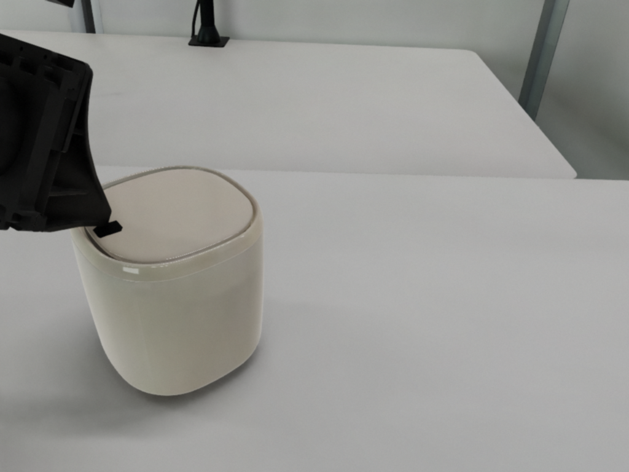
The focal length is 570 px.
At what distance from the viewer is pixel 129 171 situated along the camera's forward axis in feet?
2.472

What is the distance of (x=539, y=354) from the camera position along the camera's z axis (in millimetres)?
517

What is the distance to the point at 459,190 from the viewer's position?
2.476 feet

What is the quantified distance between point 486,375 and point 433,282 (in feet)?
0.416

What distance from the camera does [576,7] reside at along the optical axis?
127.4 centimetres

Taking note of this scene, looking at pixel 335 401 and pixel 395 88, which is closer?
pixel 335 401

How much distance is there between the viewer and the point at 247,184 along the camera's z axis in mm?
742

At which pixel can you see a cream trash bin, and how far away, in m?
(174,329), 0.404 m

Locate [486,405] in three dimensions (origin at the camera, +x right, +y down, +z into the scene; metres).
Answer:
(0.140, 0.138, 0.468)

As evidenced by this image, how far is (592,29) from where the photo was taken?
1.261 m

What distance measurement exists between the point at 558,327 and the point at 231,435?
0.322m

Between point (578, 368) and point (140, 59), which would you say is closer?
point (578, 368)

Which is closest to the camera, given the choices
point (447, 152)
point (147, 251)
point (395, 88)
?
point (147, 251)

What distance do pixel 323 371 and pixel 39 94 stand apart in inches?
12.11

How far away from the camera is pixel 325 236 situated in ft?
2.146

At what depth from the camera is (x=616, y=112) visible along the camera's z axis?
1.277 m

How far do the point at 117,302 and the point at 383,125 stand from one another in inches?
24.63

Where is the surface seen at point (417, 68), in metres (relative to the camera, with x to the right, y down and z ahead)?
(0.208, -0.339, 1.164)
